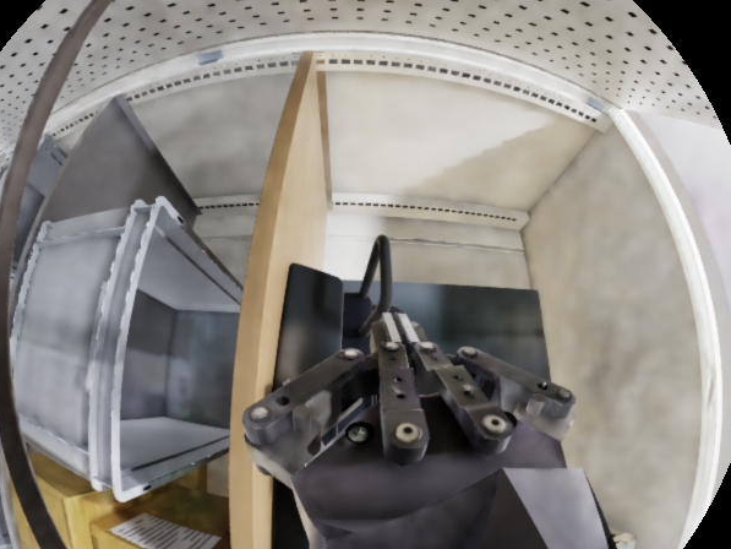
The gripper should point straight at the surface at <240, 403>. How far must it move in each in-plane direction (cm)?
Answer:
Lining up the fingers on the surface at <240, 403> means moving them 11.8 centimetres to the left and 9.4 centimetres down.
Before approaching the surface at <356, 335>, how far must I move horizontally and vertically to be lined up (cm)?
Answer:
You point straight at the surface at <356, 335> after moving 0.9 centimetres to the left and 11.2 centimetres down.
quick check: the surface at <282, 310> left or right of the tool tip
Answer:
The side of the gripper that the surface at <282, 310> is on is the left.
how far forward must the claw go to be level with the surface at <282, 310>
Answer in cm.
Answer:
Projected onto the approach axis, the distance from the fingertips to the surface at <282, 310> comes to 15.8 centimetres.
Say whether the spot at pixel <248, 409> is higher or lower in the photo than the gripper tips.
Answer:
In the photo, the spot at pixel <248, 409> appears lower than the gripper tips.
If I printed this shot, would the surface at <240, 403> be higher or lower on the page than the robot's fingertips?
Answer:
The surface at <240, 403> is lower in the shot.
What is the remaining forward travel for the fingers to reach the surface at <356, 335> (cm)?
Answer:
In the gripper's forward direction, the gap from the tips to the surface at <356, 335> measures 20.2 centimetres.
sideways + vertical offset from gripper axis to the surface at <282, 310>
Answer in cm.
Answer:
The alignment correction needed for the surface at <282, 310> in the gripper's own frame is 10.0 centimetres to the left and 5.7 centimetres down.
